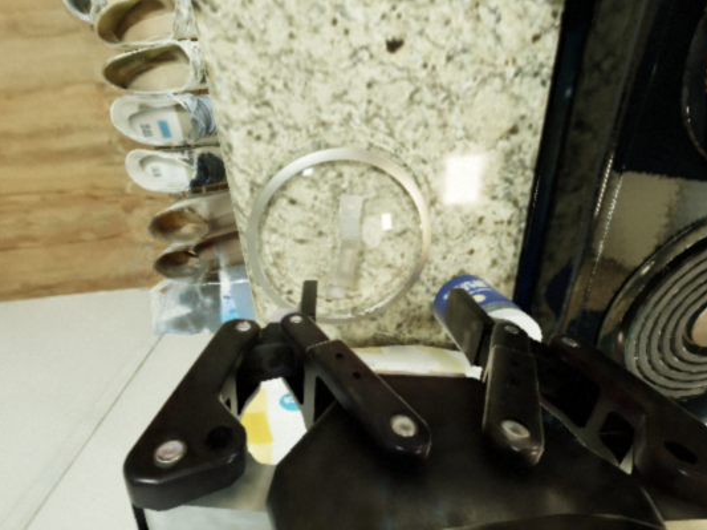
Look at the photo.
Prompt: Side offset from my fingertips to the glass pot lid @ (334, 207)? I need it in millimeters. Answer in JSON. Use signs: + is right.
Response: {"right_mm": -23}

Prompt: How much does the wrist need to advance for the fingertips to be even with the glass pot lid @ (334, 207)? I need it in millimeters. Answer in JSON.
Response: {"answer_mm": 119}

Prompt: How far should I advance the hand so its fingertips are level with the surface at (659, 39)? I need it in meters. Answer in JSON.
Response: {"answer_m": 0.080}

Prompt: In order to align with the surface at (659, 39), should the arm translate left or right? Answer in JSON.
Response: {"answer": "right"}

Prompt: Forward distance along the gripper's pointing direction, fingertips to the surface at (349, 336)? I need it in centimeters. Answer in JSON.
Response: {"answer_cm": 14.1}

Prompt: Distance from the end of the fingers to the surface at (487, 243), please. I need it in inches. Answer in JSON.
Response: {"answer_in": 7.9}

